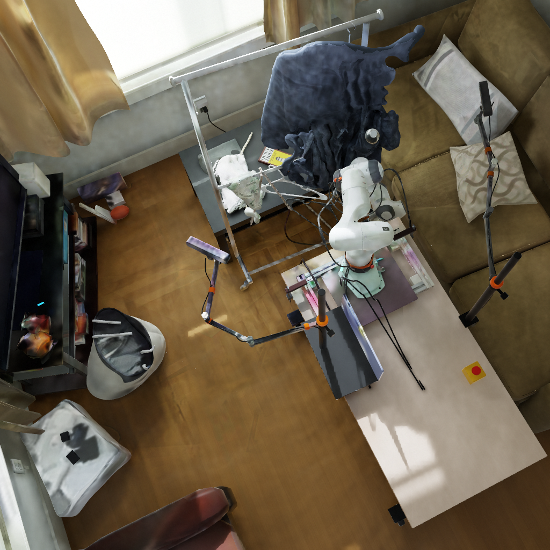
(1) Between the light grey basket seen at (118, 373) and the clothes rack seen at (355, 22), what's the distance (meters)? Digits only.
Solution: 1.99
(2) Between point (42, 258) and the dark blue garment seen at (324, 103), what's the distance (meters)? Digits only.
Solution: 1.64
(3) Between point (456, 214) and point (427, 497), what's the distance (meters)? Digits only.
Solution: 1.42
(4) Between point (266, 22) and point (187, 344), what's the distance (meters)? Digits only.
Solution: 1.78
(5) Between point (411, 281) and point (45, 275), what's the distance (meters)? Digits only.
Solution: 1.80
